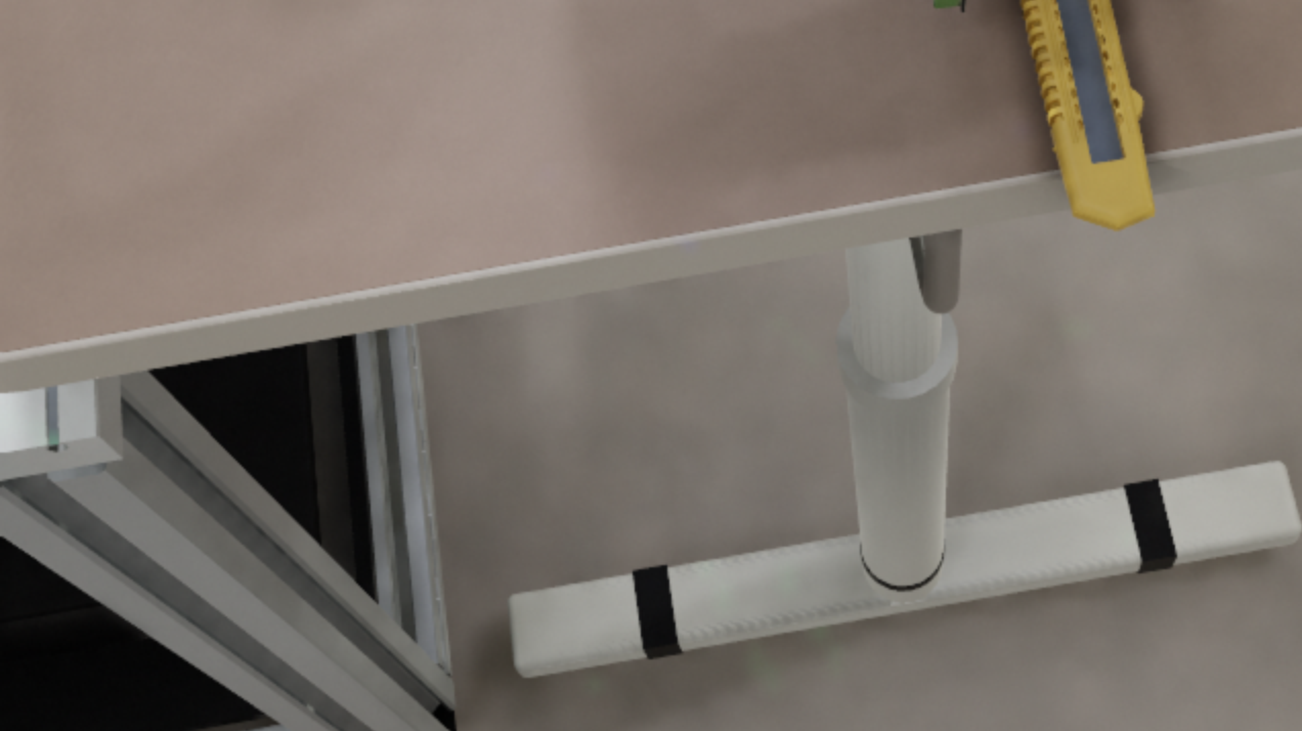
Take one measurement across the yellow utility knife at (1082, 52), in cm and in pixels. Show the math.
True size ≈ 2.4 cm
Edges: (1034, 63), (1119, 44)
Size in pixels = √((1119 − 1034)² + (63 − 44)²) = 87 px
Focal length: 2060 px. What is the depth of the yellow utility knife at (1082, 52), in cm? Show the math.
Depth = focal length × true size ÷ size in pixels = 2060 × 2.4 ÷ 87 = 56.8 cm
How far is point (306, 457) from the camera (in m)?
1.245
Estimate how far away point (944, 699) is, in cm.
139.5
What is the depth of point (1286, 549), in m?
1.421
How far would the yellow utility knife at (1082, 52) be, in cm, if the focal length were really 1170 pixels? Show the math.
Depth = focal length × true size ÷ size in pixels = 1170 × 2.4 ÷ 87 = 32.3 cm
